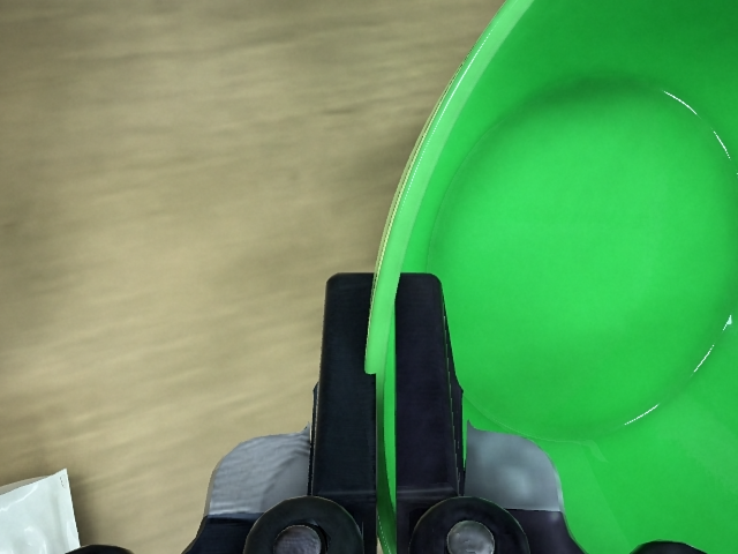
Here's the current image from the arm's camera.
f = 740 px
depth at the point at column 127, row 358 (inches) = 6.2
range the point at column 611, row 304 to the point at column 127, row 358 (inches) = 4.4
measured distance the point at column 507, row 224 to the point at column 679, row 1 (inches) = 2.2
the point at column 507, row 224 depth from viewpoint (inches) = 6.5
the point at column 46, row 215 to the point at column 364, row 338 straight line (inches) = 3.3
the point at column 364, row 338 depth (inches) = 3.8
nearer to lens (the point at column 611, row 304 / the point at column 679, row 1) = point at column 679, row 1
